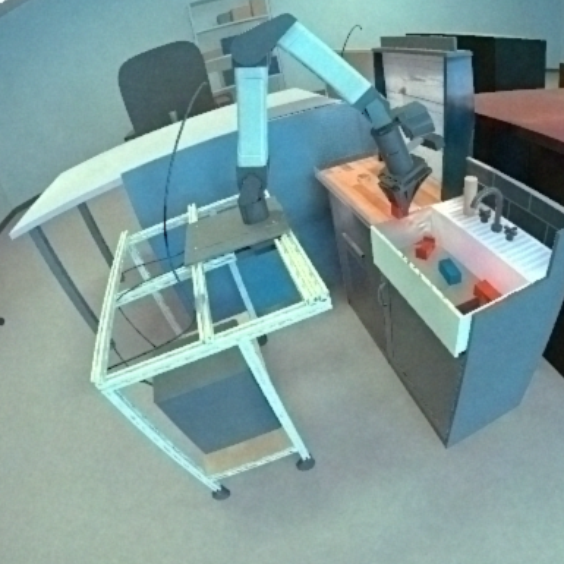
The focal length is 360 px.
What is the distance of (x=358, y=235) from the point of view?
0.962 metres

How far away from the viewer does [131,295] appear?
0.740m

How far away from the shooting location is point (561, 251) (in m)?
0.490

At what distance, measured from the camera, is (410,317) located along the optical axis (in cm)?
78.9

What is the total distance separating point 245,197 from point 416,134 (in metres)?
0.360

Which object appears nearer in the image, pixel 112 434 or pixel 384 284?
pixel 384 284

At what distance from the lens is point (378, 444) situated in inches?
35.98

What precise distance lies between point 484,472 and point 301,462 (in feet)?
1.633

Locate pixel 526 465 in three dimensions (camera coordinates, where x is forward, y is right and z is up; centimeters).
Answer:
(71.3, 63.5, -50.3)

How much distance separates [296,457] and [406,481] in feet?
1.044

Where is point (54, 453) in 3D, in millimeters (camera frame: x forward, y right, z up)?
(1136, -937, -662)

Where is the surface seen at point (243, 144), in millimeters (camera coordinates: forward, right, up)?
(655, -79, 262)

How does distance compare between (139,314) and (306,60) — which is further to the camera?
(139,314)

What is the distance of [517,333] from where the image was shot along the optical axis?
59.2 centimetres

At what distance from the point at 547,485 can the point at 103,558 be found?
1304 millimetres

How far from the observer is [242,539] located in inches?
31.13

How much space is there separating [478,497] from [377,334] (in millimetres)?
601

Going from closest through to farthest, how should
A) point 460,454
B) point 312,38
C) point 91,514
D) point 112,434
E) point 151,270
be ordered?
point 312,38, point 460,454, point 91,514, point 112,434, point 151,270

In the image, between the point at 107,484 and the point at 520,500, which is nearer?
the point at 520,500

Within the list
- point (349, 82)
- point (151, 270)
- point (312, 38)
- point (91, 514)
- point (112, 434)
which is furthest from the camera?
point (151, 270)

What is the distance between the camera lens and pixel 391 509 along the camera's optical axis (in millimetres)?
759

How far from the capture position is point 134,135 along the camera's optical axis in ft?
6.032

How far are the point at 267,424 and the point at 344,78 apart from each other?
2.513 ft
